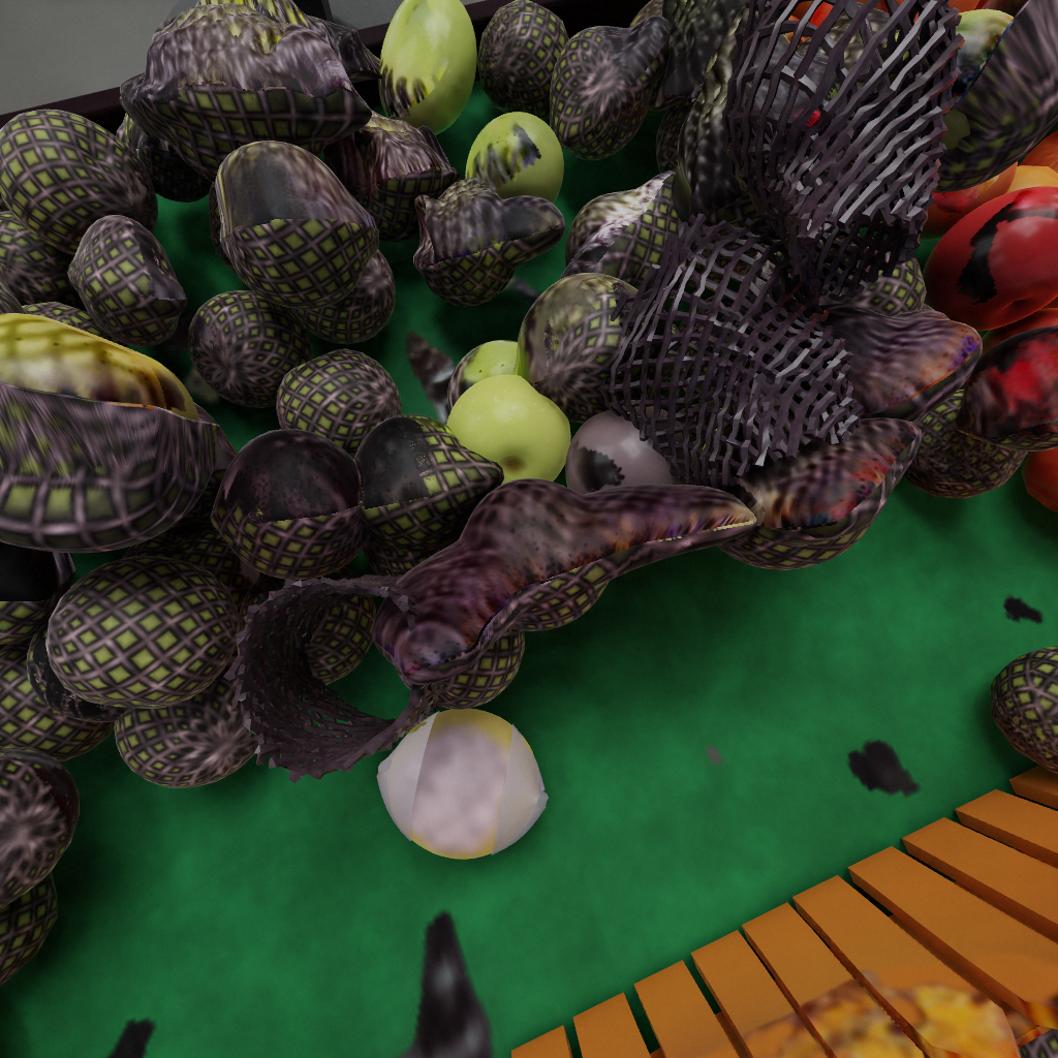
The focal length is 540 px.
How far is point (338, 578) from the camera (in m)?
0.300
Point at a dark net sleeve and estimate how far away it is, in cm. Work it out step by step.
Pixel: (788, 189)
Edges: (722, 122), (939, 158)
Span in pixels = sqrt((939 - 722)**2 + (158 - 122)**2) = 220 px
Actual span ~ 8.2 cm
Depth = focal length * actual span / span in pixels = 540 * 8.2 / 220 = 20.1 cm
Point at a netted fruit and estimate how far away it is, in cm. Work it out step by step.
Pixel: (324, 244)
Edges: (235, 270), (339, 179)
Span in pixels = sqrt((339 - 235)**2 + (270 - 179)**2) = 138 px
Actual span ~ 7.0 cm
Depth = focal length * actual span / span in pixels = 540 * 7.0 / 138 = 27.4 cm
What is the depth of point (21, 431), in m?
0.171
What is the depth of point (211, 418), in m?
0.295
